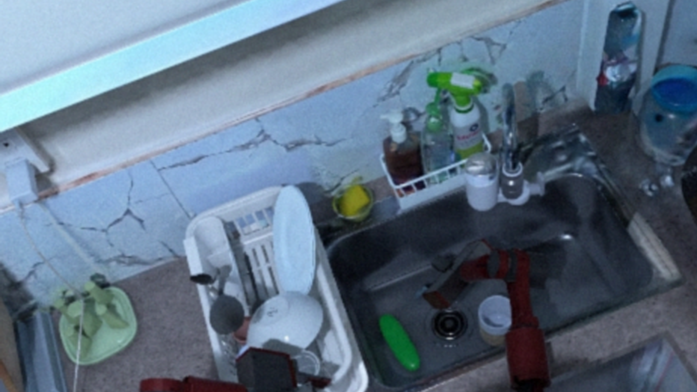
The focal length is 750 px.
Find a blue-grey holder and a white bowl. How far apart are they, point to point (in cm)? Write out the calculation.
Blue-grey holder: at (35, 362), depth ≈ 152.4 cm
White bowl: at (278, 317), depth ≈ 128.2 cm
Gap in the image plane ≈ 54.0 cm
Depth gap = 152.4 − 128.2 = 24.2 cm
Straight-line distance = √(gap in the image plane² + depth gap²) = √(54.0² + 24.2²) = 59.2 cm
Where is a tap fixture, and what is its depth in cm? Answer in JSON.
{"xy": [513, 192], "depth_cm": 136.0}
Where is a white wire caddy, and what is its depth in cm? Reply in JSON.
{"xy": [441, 189], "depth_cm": 158.1}
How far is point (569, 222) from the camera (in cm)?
170.6
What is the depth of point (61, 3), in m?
0.747
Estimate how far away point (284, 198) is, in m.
1.422
